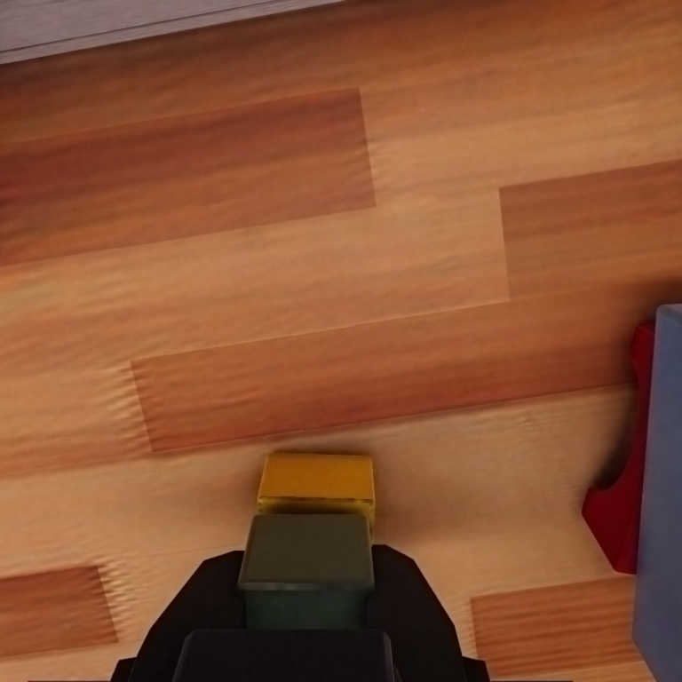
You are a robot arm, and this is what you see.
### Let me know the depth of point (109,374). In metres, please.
approx. 0.199 meters

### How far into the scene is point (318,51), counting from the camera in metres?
approx. 0.175 meters

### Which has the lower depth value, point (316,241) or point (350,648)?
point (350,648)

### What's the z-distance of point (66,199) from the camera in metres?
approx. 0.186 meters

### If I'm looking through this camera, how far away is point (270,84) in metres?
approx. 0.178 meters

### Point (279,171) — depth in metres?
approx. 0.183 meters

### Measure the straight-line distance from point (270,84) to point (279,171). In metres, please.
approx. 0.021 meters

